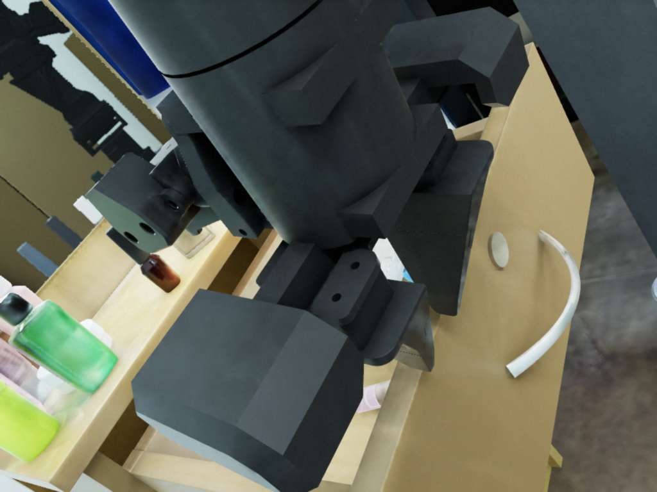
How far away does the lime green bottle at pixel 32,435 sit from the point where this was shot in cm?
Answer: 38.7
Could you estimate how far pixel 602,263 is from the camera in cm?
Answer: 105.7
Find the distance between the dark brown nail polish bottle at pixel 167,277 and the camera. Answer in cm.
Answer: 45.3
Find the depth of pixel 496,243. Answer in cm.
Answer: 32.2
